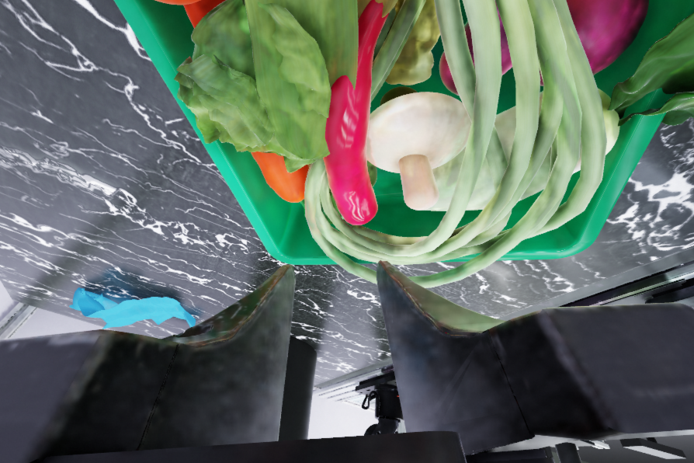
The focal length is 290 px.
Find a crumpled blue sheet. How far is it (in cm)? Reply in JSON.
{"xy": [138, 307], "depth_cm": 50.6}
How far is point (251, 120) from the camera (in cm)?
14.8
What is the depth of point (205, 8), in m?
0.131
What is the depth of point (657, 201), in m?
0.245
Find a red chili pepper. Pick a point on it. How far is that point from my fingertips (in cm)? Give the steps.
Where the fingertips would meet: pixel (337, 261), depth ≈ 14.4 cm
Red chili pepper: pixel (341, 163), depth ≈ 16.4 cm
Ahead = object depth - fingertip depth = 16.4 - 14.4 = 2.0 cm
Right of the fingertips ≈ 0.1 cm
Down from the fingertips ≈ -5.2 cm
Total distance = √(ahead² + right² + down²) = √(2.0² + 0.1² + (-5.2)²) = 5.6 cm
